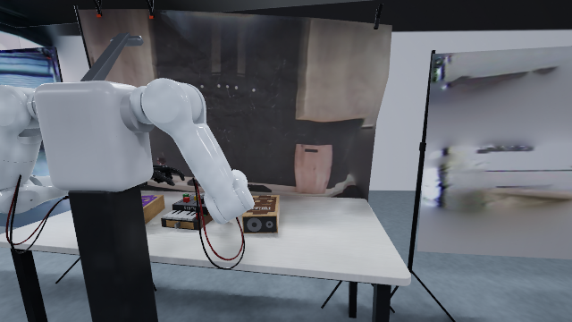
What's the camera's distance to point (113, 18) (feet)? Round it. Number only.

5

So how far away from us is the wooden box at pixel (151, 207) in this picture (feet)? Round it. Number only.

4

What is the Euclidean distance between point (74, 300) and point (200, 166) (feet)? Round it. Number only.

6

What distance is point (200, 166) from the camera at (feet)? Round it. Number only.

2

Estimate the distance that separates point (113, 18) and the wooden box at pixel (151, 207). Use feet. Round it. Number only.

4

